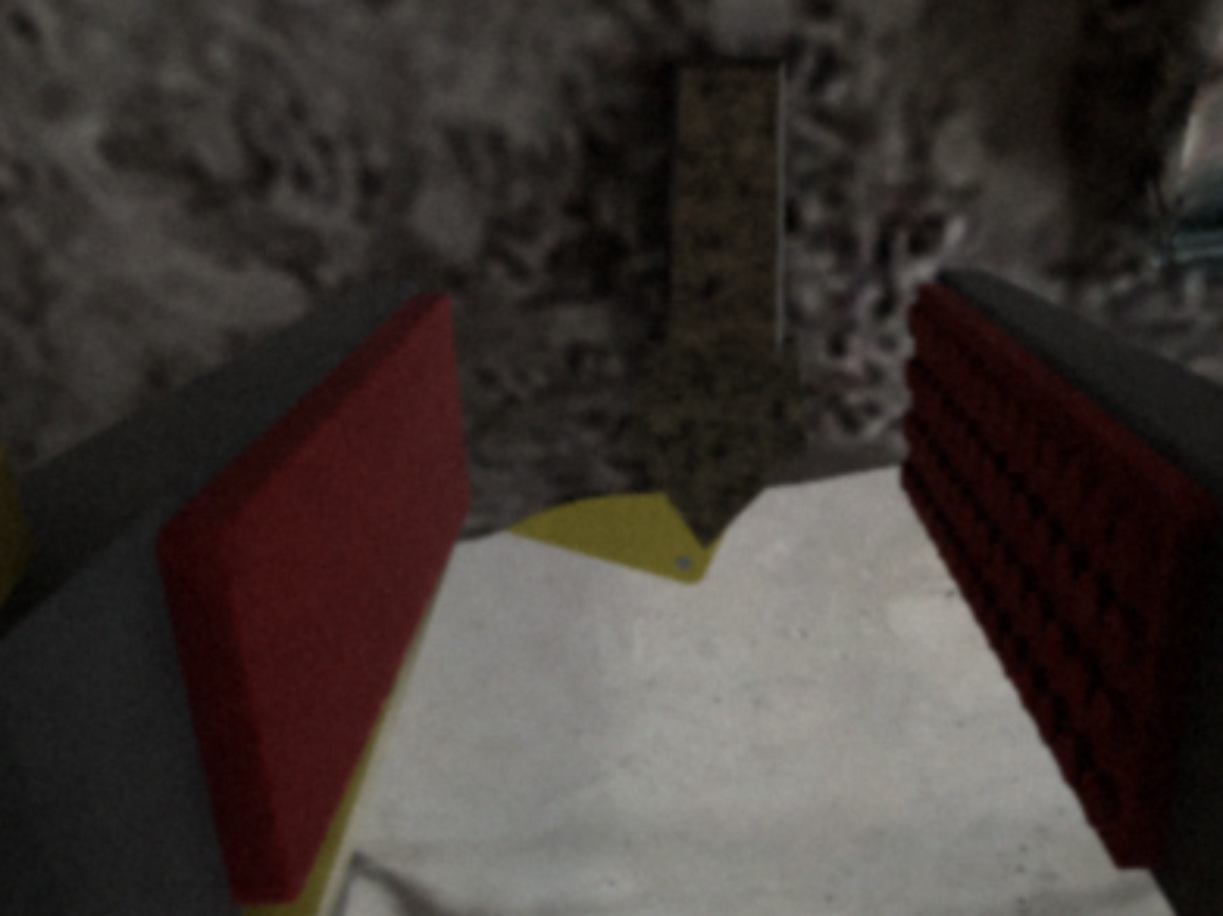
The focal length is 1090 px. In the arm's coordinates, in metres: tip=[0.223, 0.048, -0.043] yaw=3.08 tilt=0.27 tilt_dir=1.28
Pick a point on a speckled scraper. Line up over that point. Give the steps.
Speckled scraper: pixel (736, 367)
Going straight down, the gripper lands at: (697, 201)
Gap right in the image ≈ 0.005 m
Gap up in the image ≈ -0.028 m
Image right, in the arm's axes = (cos(yaw), sin(yaw)) = (cos(3.08), sin(3.08)) = (-0.998, 0.062)
Image up, in the arm's axes = (-sin(yaw), cos(yaw)) = (-0.062, -0.998)
Move = gap right × image right + gap up × image up = 0.005 × (-0.998, 0.062) + (-0.028) × (-0.062, -0.998) = (-0.003, 0.028) m
New position = tip + move = (0.223, 0.048) + (-0.003, 0.028) = (0.220, 0.076) m
Distance to move = √((-0.003)² + 0.028²) = 0.028 m
Lined up before moving (within 0.02 m)? 0.028 ≥ 0.02, so no
